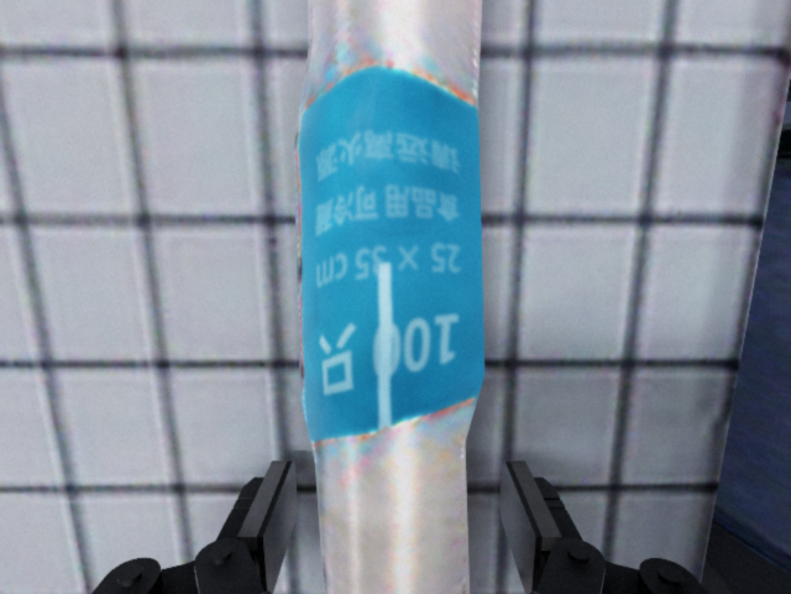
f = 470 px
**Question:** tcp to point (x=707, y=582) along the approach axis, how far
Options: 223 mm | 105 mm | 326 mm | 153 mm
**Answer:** 153 mm

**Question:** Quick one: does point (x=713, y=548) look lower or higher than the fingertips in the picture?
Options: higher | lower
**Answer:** lower

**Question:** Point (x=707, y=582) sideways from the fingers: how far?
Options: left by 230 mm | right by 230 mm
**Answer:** right by 230 mm

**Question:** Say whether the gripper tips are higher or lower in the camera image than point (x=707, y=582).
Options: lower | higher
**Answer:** higher

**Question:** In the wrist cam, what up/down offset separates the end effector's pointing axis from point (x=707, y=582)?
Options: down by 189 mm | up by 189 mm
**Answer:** down by 189 mm

